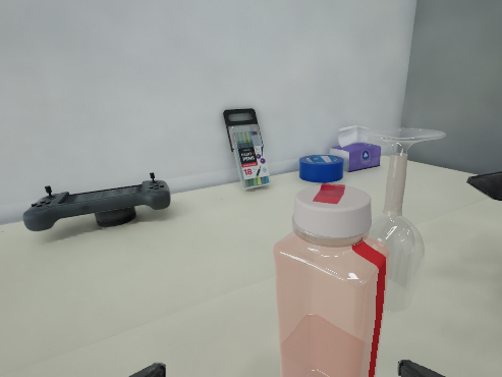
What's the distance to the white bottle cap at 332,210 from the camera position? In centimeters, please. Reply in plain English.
Along the camera's viewing axis, the white bottle cap at 332,210 is 12.2 cm out.
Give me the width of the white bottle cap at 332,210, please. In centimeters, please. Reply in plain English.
The width of the white bottle cap at 332,210 is 3.7 cm.
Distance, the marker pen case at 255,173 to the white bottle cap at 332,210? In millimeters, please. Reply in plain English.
The distance from the marker pen case at 255,173 to the white bottle cap at 332,210 is 527 mm.
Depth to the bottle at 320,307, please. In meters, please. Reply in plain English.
The camera is separated from the bottle at 320,307 by 0.138 m.
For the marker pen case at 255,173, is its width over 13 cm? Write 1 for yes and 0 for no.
0
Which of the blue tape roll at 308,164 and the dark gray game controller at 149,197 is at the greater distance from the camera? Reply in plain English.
Between the blue tape roll at 308,164 and the dark gray game controller at 149,197, the more distant from the lens is the blue tape roll.
